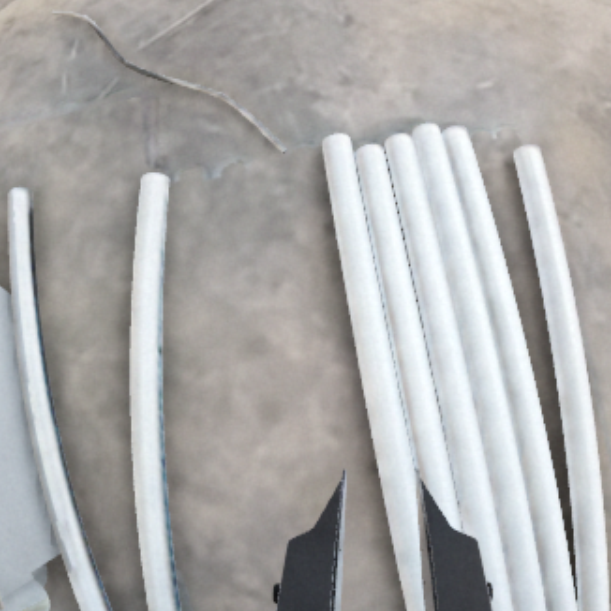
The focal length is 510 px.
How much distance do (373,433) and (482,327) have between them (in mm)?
63

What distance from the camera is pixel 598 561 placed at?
0.174m

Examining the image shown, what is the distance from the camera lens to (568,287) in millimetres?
203

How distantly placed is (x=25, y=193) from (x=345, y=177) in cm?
16.9

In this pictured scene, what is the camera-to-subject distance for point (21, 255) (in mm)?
226

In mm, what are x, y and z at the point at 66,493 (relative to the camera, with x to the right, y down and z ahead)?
(-107, 87, 201)

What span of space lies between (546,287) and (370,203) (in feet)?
0.291

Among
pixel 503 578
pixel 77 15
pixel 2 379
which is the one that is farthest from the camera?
pixel 77 15

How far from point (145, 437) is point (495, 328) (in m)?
0.154

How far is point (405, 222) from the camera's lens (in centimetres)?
21.9

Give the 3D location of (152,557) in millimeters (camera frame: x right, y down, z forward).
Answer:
(-66, 107, 190)

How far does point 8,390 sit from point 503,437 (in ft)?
0.703

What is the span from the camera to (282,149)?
0.240 metres

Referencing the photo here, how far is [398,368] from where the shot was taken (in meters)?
0.206

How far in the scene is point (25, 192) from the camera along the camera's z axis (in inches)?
9.33

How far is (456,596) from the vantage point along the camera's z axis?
0.302ft

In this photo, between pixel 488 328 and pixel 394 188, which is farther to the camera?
pixel 394 188

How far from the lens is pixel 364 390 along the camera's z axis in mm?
206

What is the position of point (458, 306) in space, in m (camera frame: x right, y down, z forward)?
(0.065, 0.001, 0.208)

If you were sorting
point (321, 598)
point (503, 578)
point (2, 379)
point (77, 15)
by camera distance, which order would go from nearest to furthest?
point (321, 598) → point (503, 578) → point (2, 379) → point (77, 15)

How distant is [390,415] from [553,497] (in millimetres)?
78

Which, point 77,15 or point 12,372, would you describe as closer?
point 12,372

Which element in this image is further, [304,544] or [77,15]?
[77,15]
